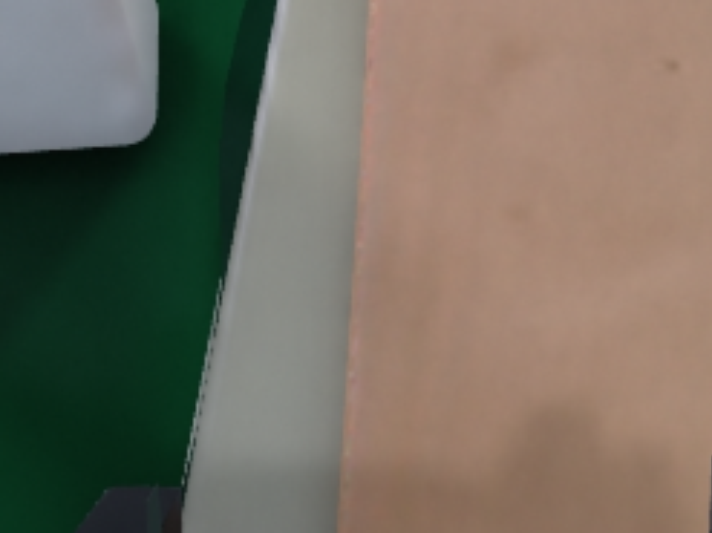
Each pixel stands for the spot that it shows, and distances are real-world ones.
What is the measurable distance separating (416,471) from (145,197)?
6.8cm

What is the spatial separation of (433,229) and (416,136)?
0.017 m

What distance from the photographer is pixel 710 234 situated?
270mm

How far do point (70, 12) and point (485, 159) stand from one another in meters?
0.065

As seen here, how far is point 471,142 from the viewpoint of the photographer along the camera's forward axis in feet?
0.921

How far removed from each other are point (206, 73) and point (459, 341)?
0.069 metres

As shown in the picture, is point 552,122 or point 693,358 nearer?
point 693,358

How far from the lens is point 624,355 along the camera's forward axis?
26.1 cm

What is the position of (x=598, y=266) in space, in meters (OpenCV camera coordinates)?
(0.036, 0.000, 0.268)

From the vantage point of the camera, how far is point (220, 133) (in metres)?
0.296

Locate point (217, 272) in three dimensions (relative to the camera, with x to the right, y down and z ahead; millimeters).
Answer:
(-21, 1, 283)

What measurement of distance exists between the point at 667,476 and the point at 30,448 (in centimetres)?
9.2

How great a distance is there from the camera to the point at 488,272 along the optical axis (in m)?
0.269

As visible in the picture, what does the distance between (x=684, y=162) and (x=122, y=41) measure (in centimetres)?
8.6

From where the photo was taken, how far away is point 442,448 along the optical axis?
0.256 m

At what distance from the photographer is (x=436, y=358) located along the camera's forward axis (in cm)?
26.3

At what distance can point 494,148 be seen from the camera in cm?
28.0

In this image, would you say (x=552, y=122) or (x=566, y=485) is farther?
(x=552, y=122)

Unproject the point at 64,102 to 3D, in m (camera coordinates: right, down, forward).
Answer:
(-0.044, -0.025, 0.283)

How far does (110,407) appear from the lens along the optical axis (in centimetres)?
27.3
